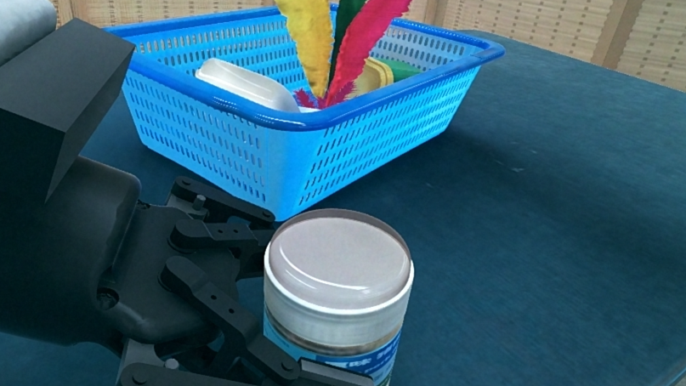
Operator: How far does the blue basket at (438, 102) lie from the point of view of this shot? In m, please.
Robot: 0.480 m, roughly.
Operator: What's the distance from my viewpoint to point (93, 183)? In m, please.
Robot: 0.175 m, roughly.
Operator: Give the depth of point (592, 166) relative to the camera. In m, please.
Robot: Its depth is about 0.536 m.
Operator: Estimate the real-world distance between point (93, 183) and the blue basket at (438, 102). In m, please.
Robot: roughly 0.368 m
Operator: Point (477, 27) vs point (461, 367): how much deeper into the scene is the first? In m, please.
Robot: Looks like 1.179 m.
Operator: camera to point (297, 33) distance pls
In m, please.
Robot: 0.394 m.
Operator: what depth is point (300, 139) at
In m, please.
Robot: Close to 0.317 m.
Operator: What's the camera's distance to point (651, 322)? In m, please.
Robot: Estimated at 0.334 m.
